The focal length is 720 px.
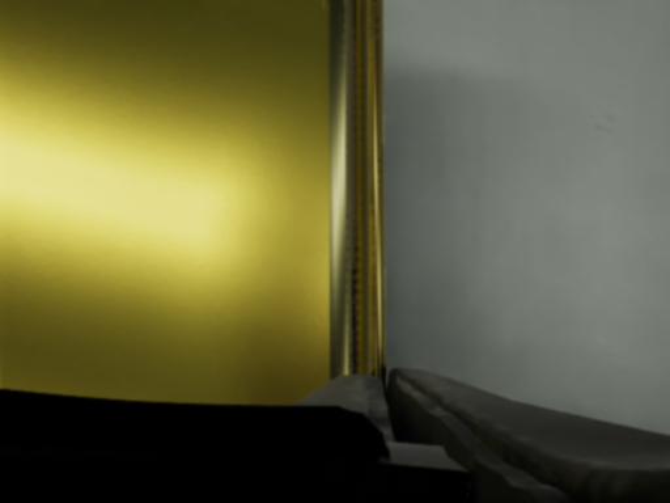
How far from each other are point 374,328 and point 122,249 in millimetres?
42

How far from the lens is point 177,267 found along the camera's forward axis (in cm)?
11.0

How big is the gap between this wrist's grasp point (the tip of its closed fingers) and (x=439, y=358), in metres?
0.073

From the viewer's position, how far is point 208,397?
10.9 cm

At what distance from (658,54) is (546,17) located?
2.8 centimetres

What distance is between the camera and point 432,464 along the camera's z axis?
0.058ft

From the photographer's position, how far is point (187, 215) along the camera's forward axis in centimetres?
11.1

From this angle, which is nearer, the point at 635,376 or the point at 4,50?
the point at 4,50

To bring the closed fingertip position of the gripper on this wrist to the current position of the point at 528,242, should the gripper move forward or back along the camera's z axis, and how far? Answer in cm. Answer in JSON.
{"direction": "forward", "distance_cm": 7.0}

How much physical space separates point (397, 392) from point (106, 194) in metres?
0.056

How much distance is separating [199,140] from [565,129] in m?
0.096

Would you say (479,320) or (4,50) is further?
(479,320)

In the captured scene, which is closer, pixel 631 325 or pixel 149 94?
pixel 149 94

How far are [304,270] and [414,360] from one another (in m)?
0.067

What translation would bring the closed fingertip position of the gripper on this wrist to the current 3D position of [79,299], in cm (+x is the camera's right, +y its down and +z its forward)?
(-4.5, -0.7, 1.1)

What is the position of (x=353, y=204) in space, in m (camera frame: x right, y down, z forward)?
(0.003, -0.007, 0.110)

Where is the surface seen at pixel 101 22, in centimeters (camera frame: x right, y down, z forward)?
(-3.6, -3.6, 11.3)

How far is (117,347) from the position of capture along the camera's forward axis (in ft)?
0.360

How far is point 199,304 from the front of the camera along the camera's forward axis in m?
0.110

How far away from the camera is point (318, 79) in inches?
4.39

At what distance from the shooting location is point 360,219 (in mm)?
109

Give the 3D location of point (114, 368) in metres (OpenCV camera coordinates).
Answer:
(-0.033, 0.018, 0.109)

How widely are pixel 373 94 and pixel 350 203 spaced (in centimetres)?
2.0

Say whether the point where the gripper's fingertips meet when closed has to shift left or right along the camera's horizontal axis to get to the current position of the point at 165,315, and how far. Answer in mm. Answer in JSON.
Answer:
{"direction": "left", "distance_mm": 31}

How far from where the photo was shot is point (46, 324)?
11.0 cm
